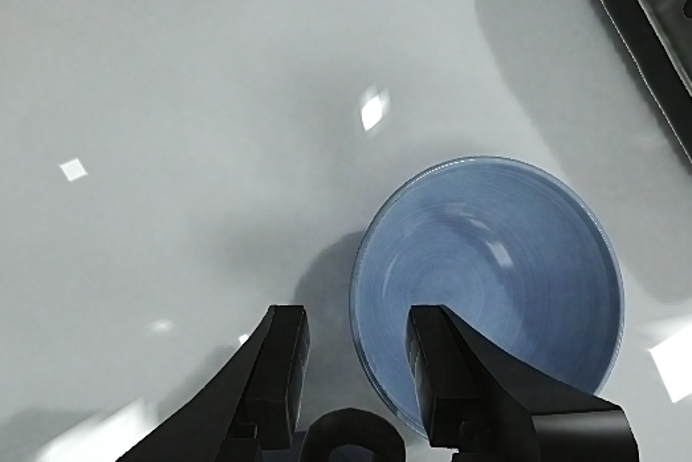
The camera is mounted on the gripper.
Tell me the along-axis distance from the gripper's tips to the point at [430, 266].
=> Close to 0.076 m.
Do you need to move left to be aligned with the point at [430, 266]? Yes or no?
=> no
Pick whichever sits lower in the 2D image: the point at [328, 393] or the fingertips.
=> The point at [328, 393] is lower in the 2D image.
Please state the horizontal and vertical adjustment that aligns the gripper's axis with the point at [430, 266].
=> You'd move 0.045 m right and 0.010 m down.
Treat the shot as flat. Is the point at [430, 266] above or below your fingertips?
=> The point at [430, 266] appears above the fingertips in the shot.
